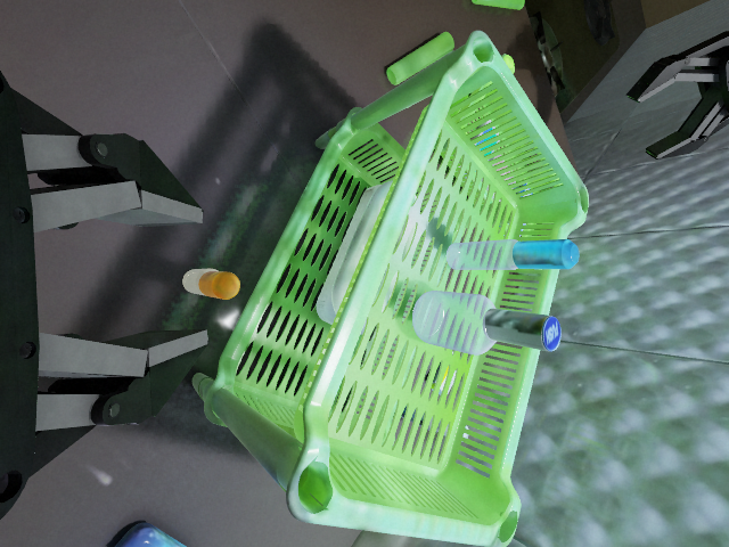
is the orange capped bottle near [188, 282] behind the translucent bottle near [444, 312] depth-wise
yes

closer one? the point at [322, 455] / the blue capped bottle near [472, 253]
the point at [322, 455]

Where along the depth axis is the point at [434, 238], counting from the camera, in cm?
~29.0 cm

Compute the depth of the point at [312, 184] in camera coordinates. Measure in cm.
~33.1 cm

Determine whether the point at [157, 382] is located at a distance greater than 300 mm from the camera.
no

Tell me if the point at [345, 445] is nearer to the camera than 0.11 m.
no

